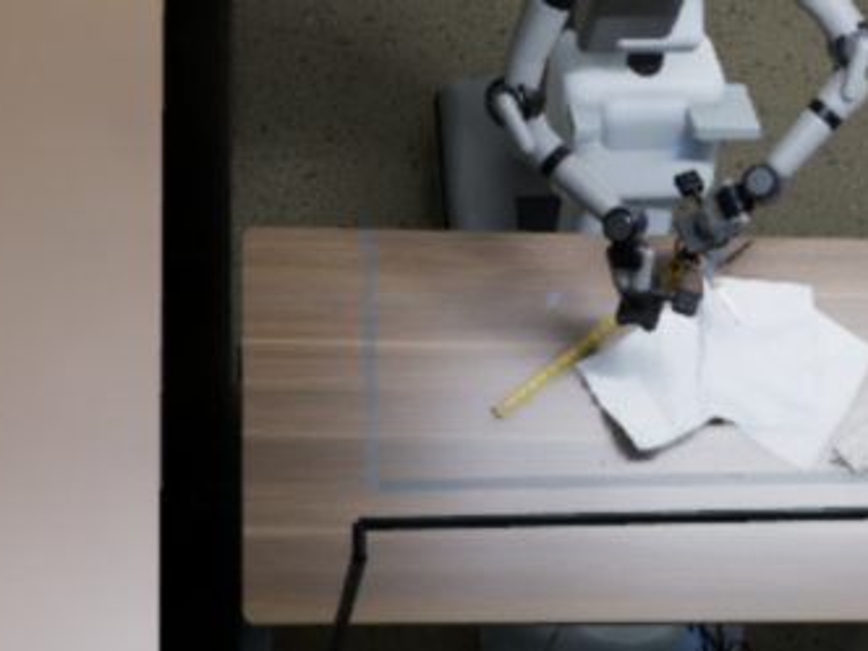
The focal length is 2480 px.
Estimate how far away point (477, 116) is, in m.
5.292
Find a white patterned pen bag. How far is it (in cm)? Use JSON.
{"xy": [866, 437], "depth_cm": 450.1}
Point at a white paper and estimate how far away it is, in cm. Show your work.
Location: (738, 364)
Edges: (757, 425), (761, 282)
Size in the image = √((761 − 757)² + (425 − 282)²) = 143 px
Actual size ≈ 27.3 cm
Depth = focal length × actual size ÷ size in the image = 2480 × 27.3 ÷ 143 = 473.5 cm
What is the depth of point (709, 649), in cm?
507.3
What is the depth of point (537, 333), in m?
4.474
